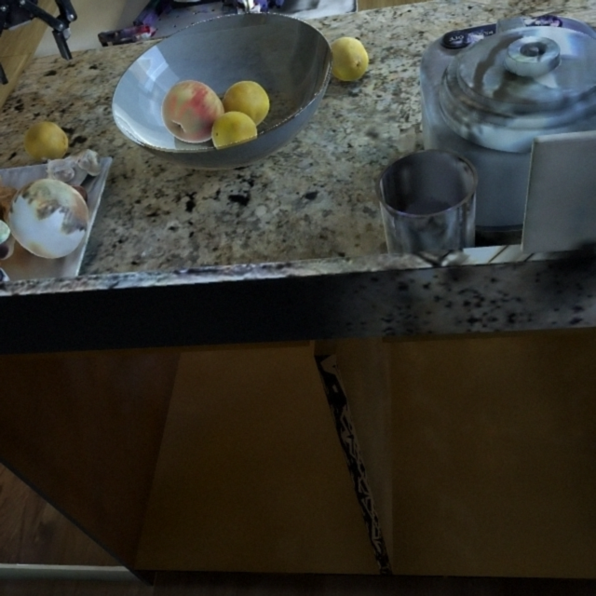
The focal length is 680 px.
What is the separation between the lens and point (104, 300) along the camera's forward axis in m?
0.689

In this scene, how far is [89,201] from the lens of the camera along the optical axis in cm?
90.6

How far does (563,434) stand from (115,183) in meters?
1.043

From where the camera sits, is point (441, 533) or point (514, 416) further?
point (514, 416)

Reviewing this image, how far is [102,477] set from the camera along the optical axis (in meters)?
1.317

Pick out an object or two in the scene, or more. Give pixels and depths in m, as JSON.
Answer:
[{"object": "round yellow fruit", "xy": [40, 137], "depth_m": 0.965}, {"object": "garlic bulb", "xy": [74, 166], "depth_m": 0.911}]

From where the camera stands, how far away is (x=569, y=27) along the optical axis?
758mm

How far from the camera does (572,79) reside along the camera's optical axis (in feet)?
2.088

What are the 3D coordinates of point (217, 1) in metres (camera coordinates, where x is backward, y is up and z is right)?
(-1.410, 0.614, -0.167)

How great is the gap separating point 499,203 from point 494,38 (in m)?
0.172

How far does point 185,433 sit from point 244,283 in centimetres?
103.2

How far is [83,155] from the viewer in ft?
3.006

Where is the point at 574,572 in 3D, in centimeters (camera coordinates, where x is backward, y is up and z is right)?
(-125.9, -50.7, 51.1)

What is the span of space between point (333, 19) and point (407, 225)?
0.624 m

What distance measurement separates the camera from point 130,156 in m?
0.979

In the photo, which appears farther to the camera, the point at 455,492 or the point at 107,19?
the point at 107,19

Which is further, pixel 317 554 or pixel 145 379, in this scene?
pixel 145 379

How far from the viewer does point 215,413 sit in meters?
1.622
